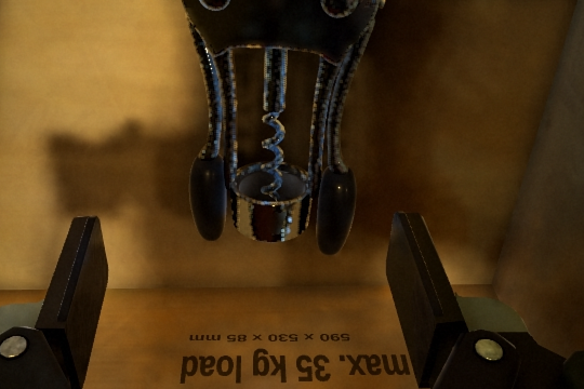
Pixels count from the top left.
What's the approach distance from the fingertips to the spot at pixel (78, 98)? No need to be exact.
6 cm.
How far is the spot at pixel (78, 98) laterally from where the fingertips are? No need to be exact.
6 cm left.
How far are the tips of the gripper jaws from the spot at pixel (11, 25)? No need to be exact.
10 cm.
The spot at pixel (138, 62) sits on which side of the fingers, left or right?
Left.
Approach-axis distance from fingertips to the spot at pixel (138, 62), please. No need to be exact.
6 cm.
